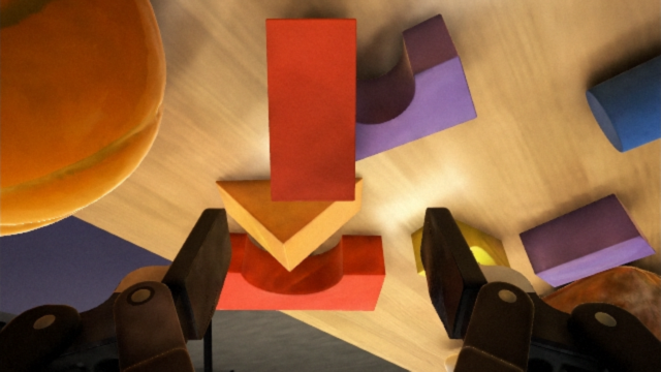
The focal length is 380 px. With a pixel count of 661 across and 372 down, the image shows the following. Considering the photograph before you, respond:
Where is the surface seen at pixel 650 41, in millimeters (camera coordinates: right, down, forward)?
(162, -73, 191)

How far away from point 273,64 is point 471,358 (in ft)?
0.42

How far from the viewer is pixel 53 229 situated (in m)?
0.51

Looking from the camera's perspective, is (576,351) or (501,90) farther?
(501,90)

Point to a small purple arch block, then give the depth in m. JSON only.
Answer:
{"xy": [409, 103], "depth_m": 0.173}

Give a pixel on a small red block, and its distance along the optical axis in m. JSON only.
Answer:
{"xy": [320, 111], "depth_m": 0.156}

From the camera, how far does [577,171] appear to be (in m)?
0.27

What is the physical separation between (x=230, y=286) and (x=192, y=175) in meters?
0.10

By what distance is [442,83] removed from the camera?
0.16 meters

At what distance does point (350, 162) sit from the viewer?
0.16 metres

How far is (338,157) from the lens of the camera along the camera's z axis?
16.0cm

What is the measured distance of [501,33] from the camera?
187 mm

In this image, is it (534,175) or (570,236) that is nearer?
(534,175)

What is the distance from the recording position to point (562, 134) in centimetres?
23.9

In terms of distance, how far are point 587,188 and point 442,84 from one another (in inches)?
7.44

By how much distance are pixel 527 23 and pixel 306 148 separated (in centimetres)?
12.5

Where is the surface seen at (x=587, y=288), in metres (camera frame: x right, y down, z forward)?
(0.252, 0.101, 0.370)

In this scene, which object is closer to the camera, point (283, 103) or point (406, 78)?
point (283, 103)

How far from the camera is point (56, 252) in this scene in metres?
0.56
